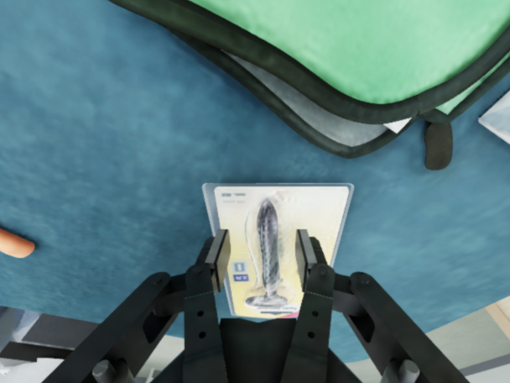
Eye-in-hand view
Ignoring sideways offset, pixel (58, 207) is ahead of the fingertips along the approach axis by 2.2 centimeters.
I need to move sideways to line up with pixel (101, 122), and the move is 9.0 centimeters left.
To point right at pixel (176, 268), I need to shift 8.4 centimeters left and 5.5 centimeters down.
